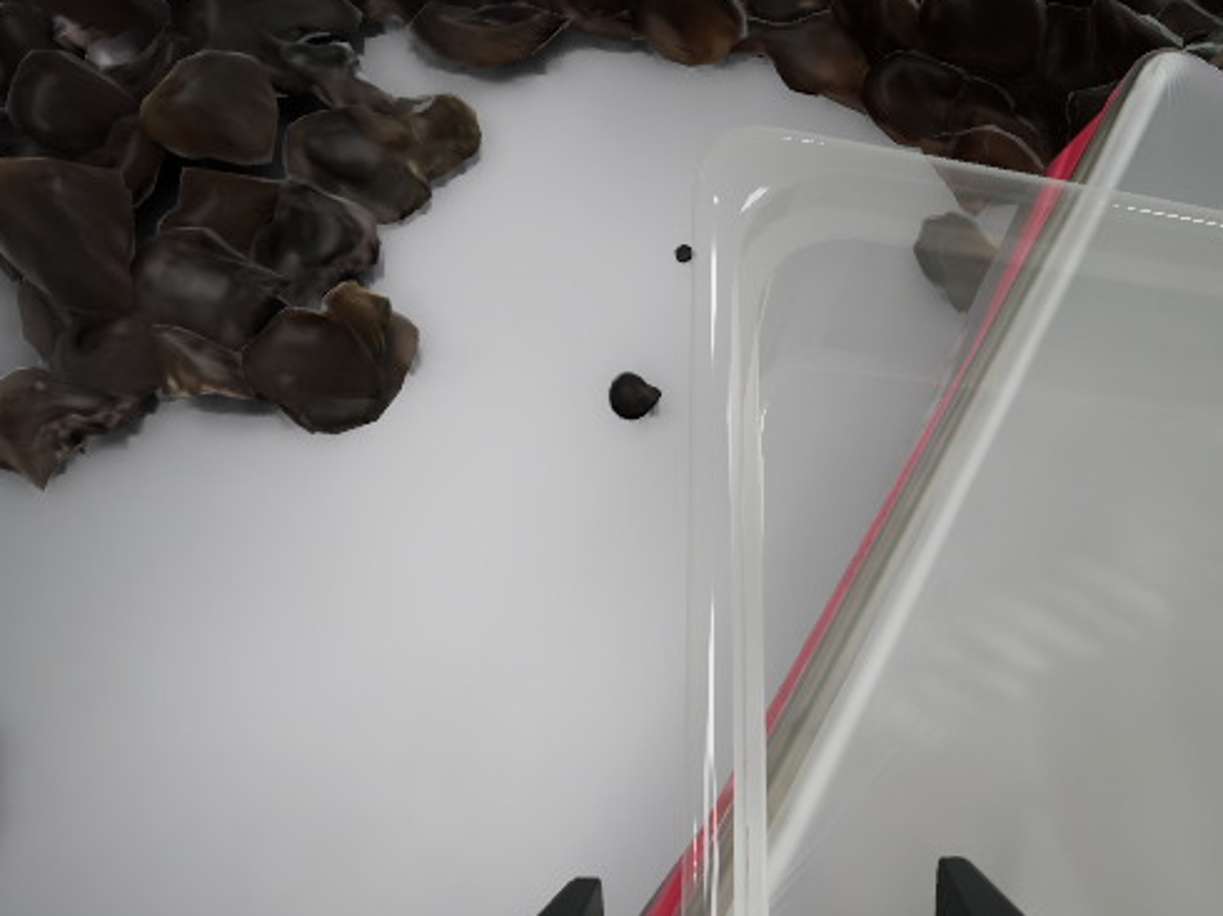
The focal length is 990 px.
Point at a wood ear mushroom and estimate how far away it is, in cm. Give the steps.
Location: (325, 360)
Edges: (282, 411), (391, 302)
Size in the image = √((391 - 282)² + (411 - 302)²) = 154 px
Physical size ≈ 3.9 cm
Distance from the camera = focal length × physical size / size in the image = 990 × 3.9 / 154 = 25.1 cm
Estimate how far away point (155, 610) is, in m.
0.230
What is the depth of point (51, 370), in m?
0.242
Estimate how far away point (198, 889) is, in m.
0.210
